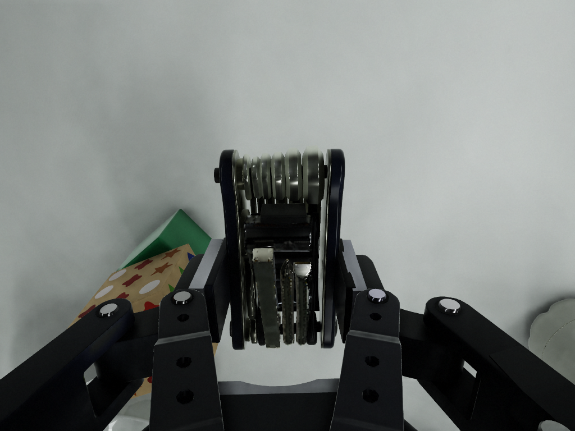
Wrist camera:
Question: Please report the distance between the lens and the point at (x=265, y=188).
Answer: Looks like 13.1 centimetres.

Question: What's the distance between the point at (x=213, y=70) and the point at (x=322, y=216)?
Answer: About 14.1 centimetres.

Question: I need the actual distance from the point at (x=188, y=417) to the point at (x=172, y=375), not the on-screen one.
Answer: Around 1.1 centimetres.

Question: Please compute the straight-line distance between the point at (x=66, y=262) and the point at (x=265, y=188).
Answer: About 23.5 centimetres, straight-line.

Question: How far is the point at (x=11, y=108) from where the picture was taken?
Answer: Maybe 25.2 centimetres.

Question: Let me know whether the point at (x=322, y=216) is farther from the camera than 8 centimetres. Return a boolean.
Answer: True

